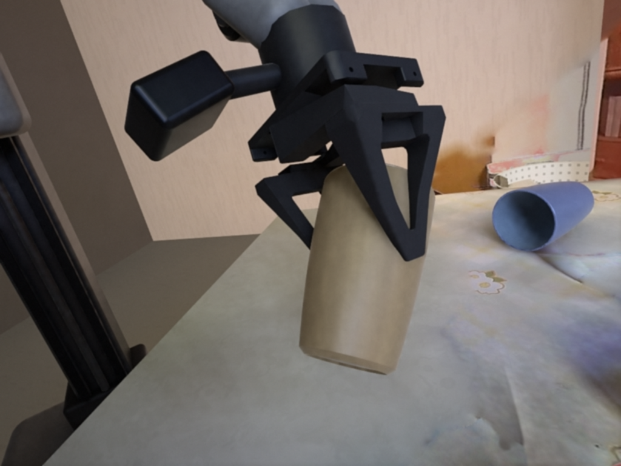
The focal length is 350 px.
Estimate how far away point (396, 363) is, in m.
0.172
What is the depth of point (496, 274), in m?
0.362
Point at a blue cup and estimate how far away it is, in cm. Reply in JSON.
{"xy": [540, 204], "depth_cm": 44.9}
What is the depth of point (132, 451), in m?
0.247
